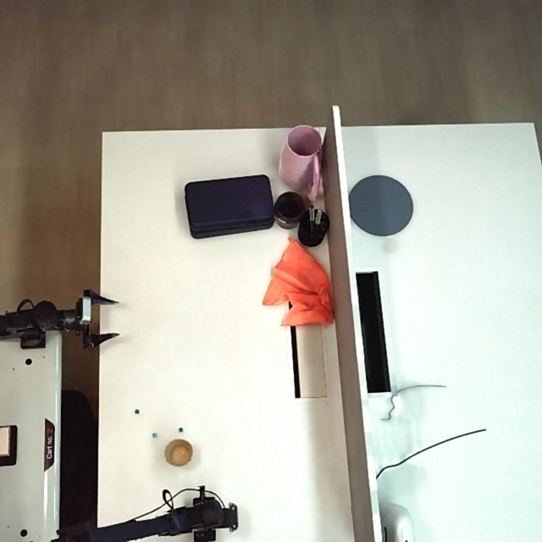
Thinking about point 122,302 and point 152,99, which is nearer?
point 122,302

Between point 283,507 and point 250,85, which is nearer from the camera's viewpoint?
point 283,507

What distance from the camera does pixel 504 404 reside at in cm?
225.5

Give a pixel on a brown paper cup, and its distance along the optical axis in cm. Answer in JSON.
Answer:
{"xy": [176, 448], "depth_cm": 215.0}

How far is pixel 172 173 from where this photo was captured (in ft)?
7.959

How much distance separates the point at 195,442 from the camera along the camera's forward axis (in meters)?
2.164

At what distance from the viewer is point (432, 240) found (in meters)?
2.407

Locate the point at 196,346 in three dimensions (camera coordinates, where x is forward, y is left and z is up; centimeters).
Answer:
(225.2, 21.8, -22.3)

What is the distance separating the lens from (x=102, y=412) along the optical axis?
2174mm

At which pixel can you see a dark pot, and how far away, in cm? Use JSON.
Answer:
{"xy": [285, 207], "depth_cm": 241.0}

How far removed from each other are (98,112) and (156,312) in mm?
1377

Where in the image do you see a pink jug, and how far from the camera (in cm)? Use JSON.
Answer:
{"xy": [298, 144], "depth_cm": 239.5}

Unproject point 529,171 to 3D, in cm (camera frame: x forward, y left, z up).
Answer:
(250.8, -84.8, 32.6)

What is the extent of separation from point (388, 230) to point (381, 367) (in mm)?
429

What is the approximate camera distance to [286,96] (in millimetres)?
3397

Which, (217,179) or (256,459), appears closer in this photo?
(256,459)

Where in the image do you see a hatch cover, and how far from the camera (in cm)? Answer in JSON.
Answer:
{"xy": [311, 385], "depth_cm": 223.5}

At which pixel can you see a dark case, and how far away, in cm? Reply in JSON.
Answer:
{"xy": [242, 199], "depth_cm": 231.7}

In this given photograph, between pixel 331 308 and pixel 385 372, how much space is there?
246 mm

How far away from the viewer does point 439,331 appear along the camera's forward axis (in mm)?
2314

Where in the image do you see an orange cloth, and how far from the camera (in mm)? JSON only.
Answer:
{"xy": [297, 282], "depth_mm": 2304}

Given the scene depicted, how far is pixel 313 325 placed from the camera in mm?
2293

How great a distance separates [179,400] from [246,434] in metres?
0.216
